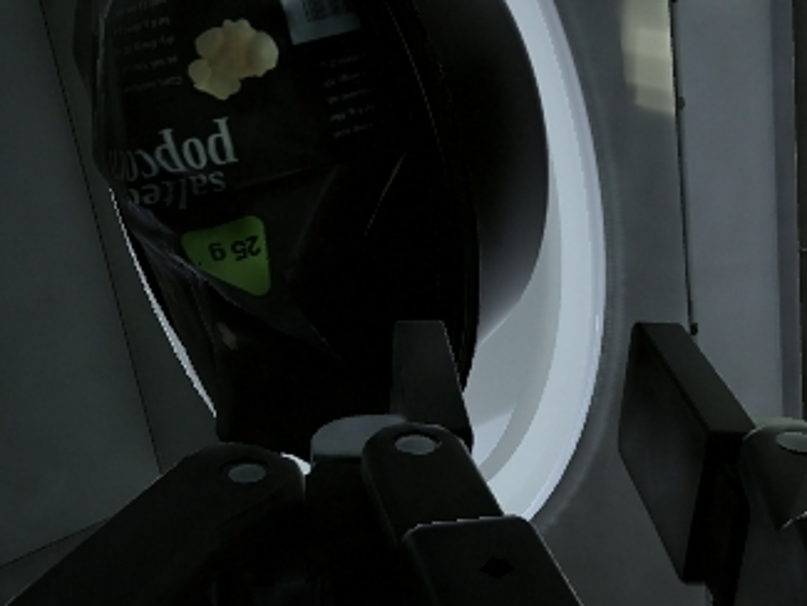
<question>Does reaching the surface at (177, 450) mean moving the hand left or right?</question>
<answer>left</answer>
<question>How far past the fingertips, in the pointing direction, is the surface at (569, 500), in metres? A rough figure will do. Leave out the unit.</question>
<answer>0.13</answer>
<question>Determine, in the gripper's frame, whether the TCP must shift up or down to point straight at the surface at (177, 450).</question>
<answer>down</answer>
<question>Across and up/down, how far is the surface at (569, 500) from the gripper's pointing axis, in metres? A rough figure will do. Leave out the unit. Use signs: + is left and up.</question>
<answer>[-0.04, -0.10]</answer>
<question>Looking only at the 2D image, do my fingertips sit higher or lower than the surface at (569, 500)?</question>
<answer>higher</answer>
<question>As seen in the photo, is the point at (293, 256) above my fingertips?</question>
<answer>yes</answer>
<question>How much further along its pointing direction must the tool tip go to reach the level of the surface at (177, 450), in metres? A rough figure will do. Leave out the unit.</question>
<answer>0.34</answer>
